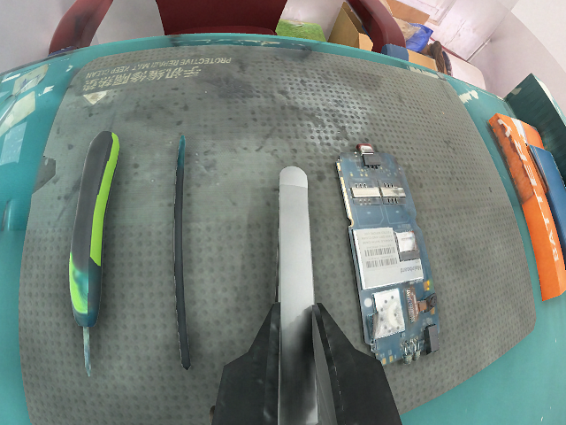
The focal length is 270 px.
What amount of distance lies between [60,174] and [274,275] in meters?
0.129

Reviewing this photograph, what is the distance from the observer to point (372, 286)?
0.119 m

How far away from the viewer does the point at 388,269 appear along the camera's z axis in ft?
0.408

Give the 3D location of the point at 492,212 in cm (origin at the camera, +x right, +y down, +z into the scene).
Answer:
(16.6, 0.0, 16.6)

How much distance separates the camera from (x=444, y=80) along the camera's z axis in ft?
0.744

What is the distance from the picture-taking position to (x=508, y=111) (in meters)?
0.257

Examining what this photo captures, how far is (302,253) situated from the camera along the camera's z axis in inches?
3.75

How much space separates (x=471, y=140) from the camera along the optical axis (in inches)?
7.61

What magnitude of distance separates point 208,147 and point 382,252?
0.345ft

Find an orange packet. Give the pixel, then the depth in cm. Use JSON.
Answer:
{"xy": [529, 183], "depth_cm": 17.5}

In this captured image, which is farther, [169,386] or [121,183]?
[121,183]

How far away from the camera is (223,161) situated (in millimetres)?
132

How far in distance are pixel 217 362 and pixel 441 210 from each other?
0.511 feet

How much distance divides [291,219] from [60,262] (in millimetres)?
112

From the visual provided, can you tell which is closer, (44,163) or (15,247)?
(15,247)

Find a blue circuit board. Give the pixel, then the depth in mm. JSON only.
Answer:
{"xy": [409, 328], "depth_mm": 116}

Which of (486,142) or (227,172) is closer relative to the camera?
(227,172)

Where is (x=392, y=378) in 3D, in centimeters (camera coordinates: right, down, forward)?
(5.5, 8.3, 10.7)

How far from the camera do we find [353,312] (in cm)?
11.7

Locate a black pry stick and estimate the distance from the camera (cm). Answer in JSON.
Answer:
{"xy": [177, 235], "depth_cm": 11.0}
